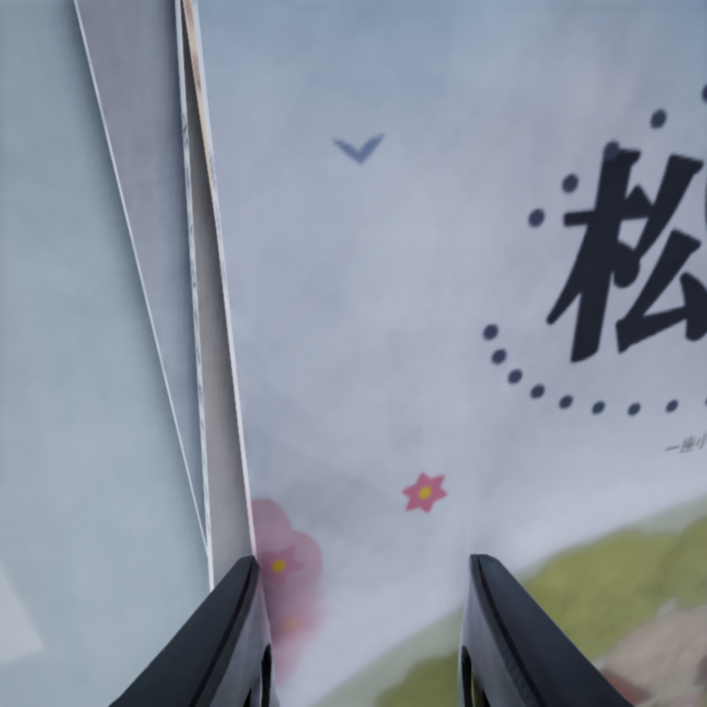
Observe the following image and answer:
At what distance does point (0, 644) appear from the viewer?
122mm

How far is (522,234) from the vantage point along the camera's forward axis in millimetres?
82

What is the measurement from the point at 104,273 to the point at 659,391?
0.290ft

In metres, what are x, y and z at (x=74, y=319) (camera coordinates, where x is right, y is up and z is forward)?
(-0.043, 0.005, 0.101)

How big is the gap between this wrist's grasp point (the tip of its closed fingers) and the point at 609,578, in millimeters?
52

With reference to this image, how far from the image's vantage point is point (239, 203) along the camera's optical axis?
0.069 meters

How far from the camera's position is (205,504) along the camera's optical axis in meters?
0.104

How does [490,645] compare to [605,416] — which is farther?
[605,416]

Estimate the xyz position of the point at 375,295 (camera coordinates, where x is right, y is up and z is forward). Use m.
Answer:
(0.003, 0.007, 0.079)

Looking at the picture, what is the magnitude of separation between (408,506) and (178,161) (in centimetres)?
5.8

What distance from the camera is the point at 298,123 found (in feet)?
0.222

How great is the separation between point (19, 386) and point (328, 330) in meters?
0.055

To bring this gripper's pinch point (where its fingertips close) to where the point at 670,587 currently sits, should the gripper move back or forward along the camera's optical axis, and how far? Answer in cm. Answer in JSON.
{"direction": "forward", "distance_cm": 3.1}

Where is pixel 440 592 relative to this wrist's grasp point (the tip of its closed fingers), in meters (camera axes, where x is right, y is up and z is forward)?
(0.013, -0.004, 0.010)

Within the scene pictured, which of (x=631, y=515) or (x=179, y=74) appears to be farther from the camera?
(x=631, y=515)

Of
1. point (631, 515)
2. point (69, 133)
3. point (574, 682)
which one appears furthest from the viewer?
point (631, 515)

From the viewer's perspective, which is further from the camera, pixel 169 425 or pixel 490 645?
pixel 169 425

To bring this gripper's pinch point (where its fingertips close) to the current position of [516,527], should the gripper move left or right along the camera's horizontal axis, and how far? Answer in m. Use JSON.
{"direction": "right", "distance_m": 0.025}

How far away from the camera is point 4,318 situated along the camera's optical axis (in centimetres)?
9.7

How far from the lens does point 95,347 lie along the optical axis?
0.104 metres

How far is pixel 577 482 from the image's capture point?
105 millimetres

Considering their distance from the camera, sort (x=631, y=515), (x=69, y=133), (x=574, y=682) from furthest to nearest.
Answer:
(x=631, y=515), (x=69, y=133), (x=574, y=682)

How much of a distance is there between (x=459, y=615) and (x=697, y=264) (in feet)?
0.221

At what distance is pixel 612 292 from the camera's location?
3.56 inches

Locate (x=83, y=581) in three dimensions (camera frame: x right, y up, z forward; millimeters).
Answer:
(-51, -43, 122)

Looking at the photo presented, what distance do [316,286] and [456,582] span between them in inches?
2.30
